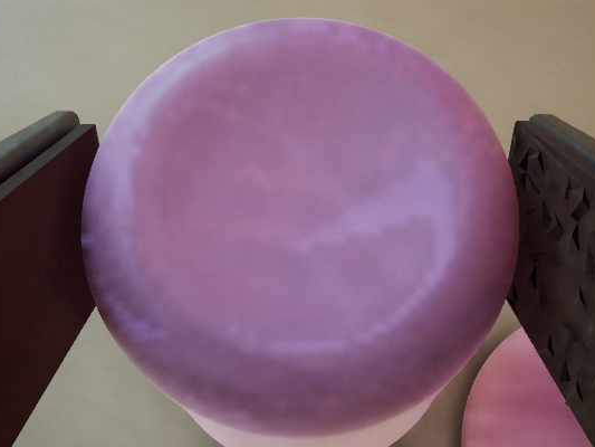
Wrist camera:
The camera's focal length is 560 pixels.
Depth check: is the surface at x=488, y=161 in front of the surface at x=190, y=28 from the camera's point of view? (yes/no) Yes
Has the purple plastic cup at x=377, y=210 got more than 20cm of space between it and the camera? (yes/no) No
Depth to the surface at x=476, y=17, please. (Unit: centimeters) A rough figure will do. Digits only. 19
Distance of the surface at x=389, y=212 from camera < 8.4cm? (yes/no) Yes
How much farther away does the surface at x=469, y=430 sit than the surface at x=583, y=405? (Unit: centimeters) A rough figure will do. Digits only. 8
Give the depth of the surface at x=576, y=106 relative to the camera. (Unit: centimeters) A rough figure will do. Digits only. 18
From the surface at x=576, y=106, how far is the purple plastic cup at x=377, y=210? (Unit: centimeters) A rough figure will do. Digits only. 14
